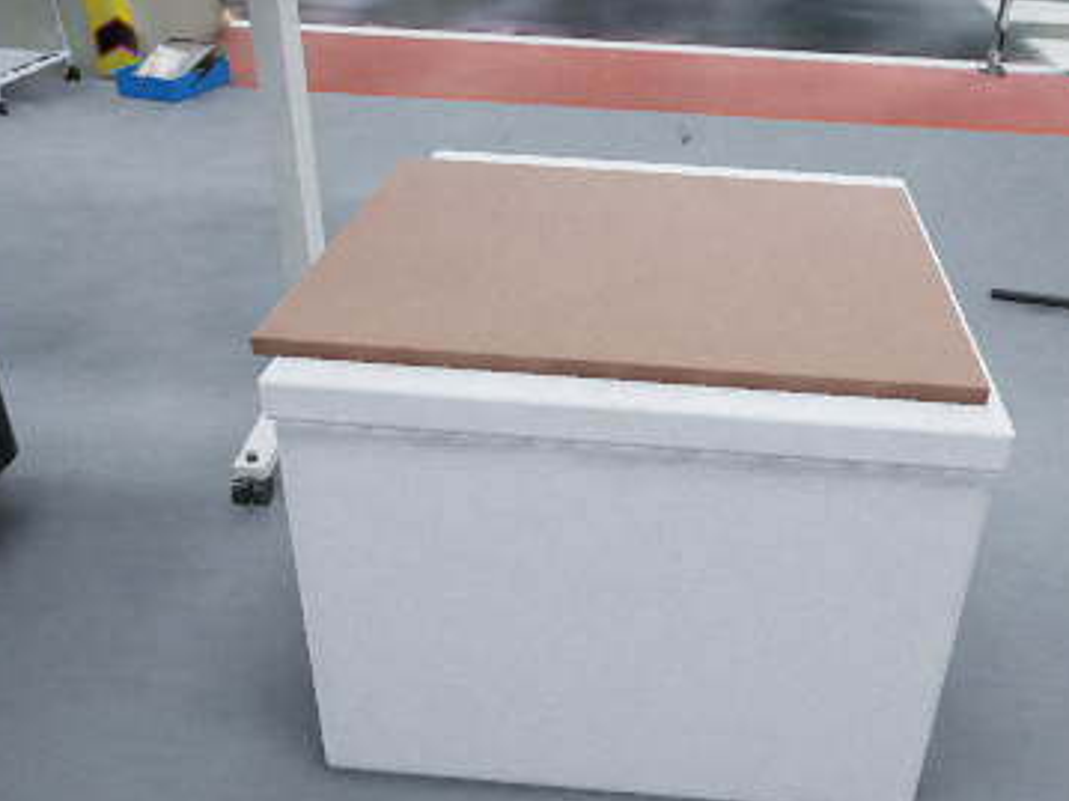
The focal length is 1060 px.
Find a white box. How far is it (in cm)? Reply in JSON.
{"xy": [772, 608], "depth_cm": 90.9}
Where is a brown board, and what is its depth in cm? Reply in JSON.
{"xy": [486, 302], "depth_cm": 91.9}
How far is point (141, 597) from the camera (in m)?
1.27
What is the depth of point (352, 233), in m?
1.04
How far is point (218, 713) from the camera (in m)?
1.12
